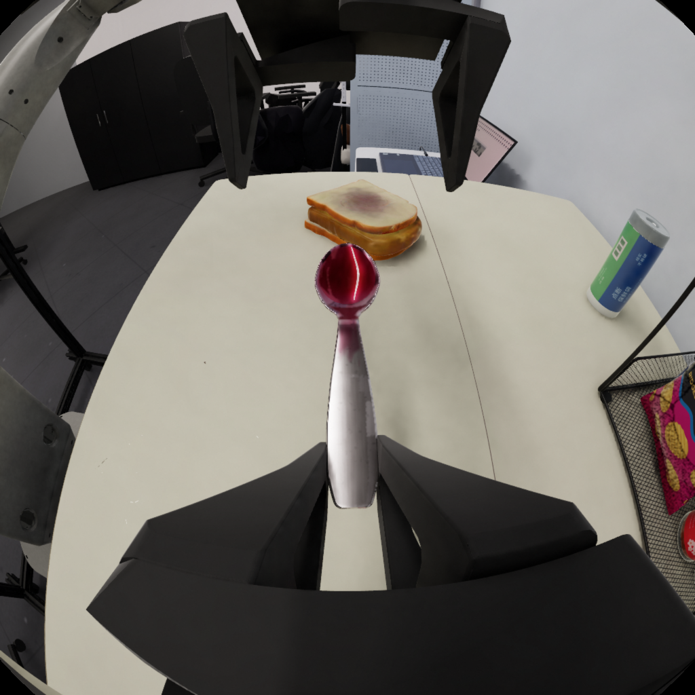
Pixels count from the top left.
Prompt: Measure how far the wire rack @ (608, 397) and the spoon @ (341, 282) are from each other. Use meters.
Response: 0.321

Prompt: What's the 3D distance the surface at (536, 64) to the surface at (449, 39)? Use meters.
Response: 0.981

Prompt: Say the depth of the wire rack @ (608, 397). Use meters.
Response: 0.268

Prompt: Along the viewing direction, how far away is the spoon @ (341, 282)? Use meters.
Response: 0.154

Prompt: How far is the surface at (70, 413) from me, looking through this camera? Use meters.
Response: 0.670

